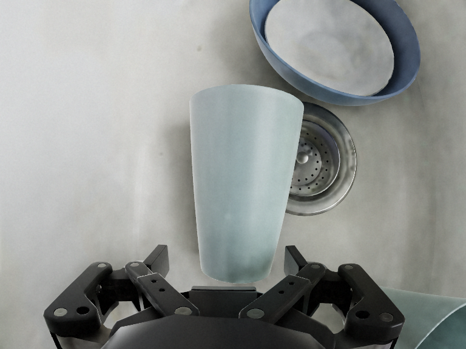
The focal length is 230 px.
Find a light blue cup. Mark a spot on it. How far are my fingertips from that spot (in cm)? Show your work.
Where the fingertips would meet: at (226, 252), depth ≈ 17.3 cm
Light blue cup: at (233, 240), depth ≈ 14.3 cm
Forward = object depth - fingertip depth = 14.3 - 17.3 = -3.0 cm
Right of the fingertips ≈ 0.5 cm
Down from the fingertips ≈ -1.9 cm
Straight-line distance = √(forward² + right² + down²) = √((-3.0)² + 0.5² + (-1.9)²) = 3.6 cm
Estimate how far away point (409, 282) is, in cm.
17.2
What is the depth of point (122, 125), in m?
0.19
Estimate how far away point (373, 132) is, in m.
0.20
